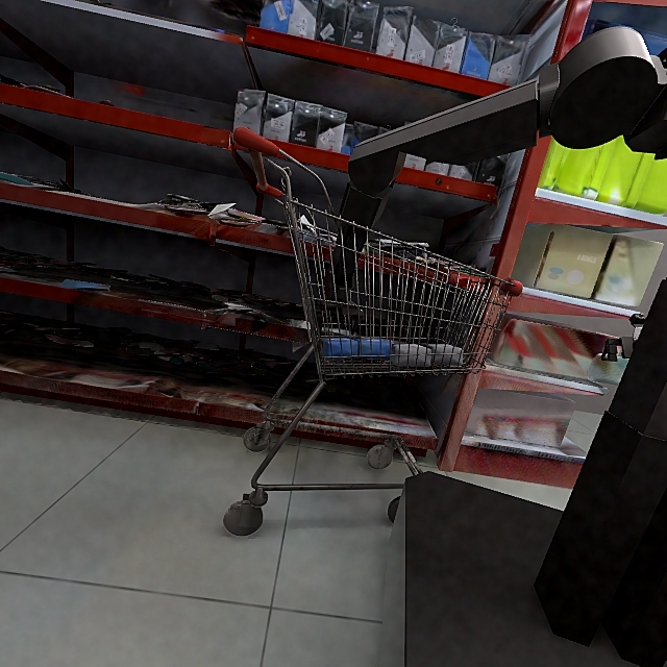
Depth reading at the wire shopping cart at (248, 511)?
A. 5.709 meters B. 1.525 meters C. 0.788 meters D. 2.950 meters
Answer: C
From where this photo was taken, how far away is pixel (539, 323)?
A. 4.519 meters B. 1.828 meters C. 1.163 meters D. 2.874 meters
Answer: C
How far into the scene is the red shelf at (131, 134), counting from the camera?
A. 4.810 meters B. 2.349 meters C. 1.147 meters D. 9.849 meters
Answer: C
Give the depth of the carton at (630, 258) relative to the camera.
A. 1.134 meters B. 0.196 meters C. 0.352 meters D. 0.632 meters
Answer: A
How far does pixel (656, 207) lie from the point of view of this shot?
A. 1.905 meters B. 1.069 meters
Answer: B
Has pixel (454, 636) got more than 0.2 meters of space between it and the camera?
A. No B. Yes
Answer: B
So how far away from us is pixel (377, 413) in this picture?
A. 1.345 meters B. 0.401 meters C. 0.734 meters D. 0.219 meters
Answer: A
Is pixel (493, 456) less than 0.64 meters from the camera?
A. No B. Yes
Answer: A
